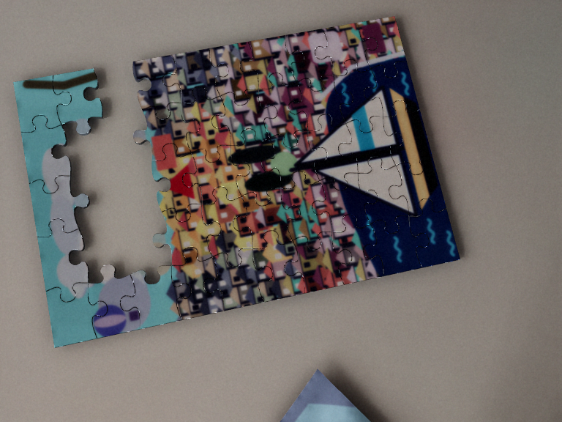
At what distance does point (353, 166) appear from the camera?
25.4 cm

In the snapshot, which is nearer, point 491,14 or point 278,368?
point 278,368

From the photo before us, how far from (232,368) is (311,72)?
0.114 m

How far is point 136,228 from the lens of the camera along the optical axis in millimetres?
246

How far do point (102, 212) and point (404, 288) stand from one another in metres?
0.114

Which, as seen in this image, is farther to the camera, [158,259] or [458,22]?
[458,22]

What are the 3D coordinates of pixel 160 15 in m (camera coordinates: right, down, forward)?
(-0.047, -0.076, 0.263)

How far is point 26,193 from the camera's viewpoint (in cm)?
24.6

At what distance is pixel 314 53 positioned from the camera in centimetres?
26.1

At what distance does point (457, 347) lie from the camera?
0.806 ft

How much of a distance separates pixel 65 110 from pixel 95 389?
0.101m

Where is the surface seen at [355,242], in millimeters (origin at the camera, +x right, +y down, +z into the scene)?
(27, 11, 248)

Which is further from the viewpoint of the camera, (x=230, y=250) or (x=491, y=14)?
(x=491, y=14)

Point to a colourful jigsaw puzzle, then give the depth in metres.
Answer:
(349, 73), 0.261 metres

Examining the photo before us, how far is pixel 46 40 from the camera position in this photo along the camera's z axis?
258 millimetres

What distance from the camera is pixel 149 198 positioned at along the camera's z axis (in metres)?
0.248

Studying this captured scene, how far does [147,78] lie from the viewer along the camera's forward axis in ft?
0.839

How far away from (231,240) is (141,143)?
0.049 meters
